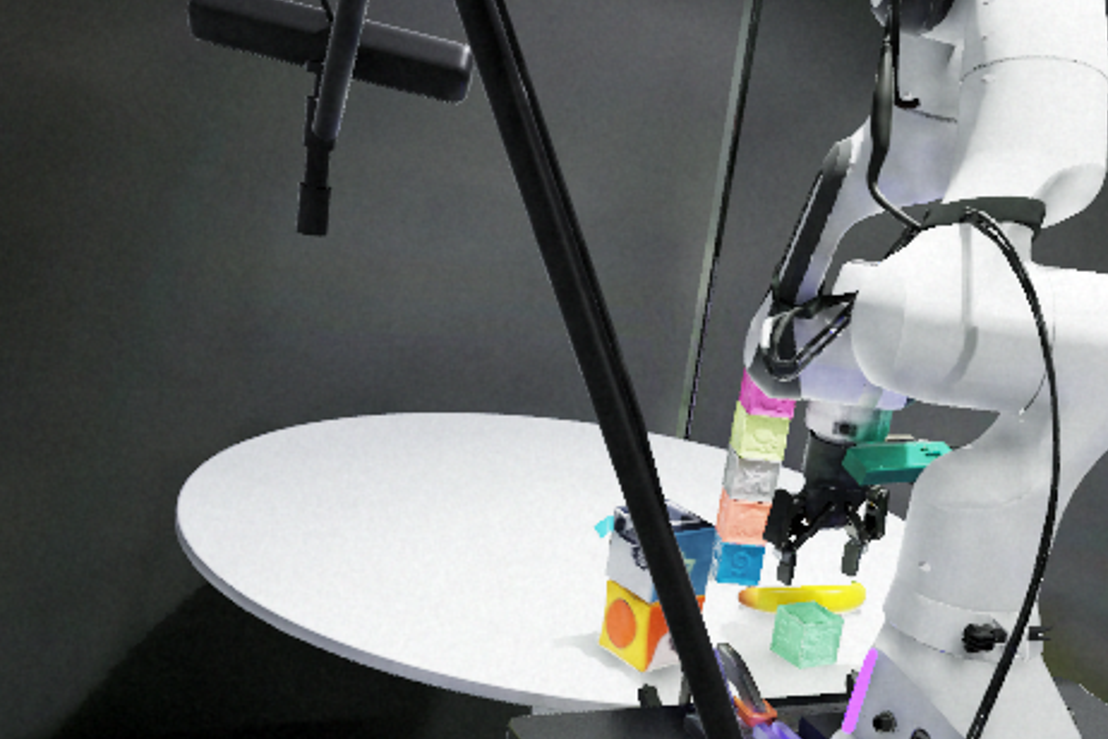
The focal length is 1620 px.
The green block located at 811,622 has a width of 0.07m.
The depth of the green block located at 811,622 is 1.74m.
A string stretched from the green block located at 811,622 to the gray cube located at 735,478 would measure 0.24m.
